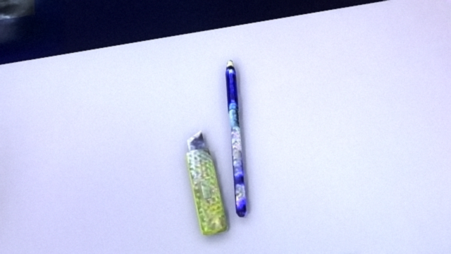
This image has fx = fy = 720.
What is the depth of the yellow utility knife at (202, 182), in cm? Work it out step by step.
Real size ~ 2.0 cm
Edge pixels: (191, 185), (216, 180)
Apparent size = sqrt((216 - 191)**2 + (185 - 180)**2) = 25 px
Distance from the camera = focal length * real size / apparent size = 720 * 2.0 / 25 = 57.6 cm
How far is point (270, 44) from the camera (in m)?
0.662
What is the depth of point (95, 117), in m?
0.625
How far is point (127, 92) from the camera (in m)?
0.639
